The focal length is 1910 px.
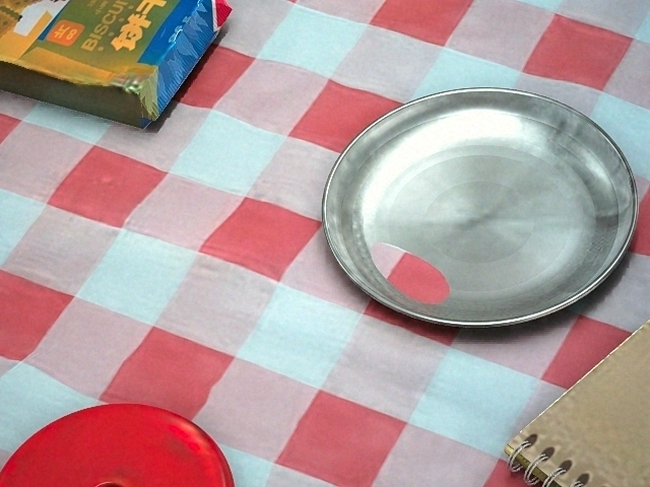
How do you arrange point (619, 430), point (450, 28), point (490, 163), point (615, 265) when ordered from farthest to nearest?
point (450, 28) > point (490, 163) > point (615, 265) > point (619, 430)

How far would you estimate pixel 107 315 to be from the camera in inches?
32.18

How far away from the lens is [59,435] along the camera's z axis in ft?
2.503

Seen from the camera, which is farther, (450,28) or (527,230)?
(450,28)

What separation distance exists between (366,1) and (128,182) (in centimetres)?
15.7

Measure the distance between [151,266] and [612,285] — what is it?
0.199m

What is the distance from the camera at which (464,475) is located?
750mm

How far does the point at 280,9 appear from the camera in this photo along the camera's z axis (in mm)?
936

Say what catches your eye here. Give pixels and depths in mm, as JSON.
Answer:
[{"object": "silver metal plate", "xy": [481, 159], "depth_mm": 857}]

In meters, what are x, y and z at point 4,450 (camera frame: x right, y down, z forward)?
(-0.130, 0.084, 0.775)

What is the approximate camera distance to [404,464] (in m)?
0.755

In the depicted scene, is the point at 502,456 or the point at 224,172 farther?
the point at 224,172

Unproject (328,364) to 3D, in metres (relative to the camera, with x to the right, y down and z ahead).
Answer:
(0.001, 0.050, 0.789)

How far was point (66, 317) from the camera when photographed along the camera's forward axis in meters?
0.819

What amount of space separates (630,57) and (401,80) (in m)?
0.108

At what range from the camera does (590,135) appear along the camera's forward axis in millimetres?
847

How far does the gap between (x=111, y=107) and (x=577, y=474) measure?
11.45 inches

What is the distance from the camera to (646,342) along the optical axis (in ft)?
2.527
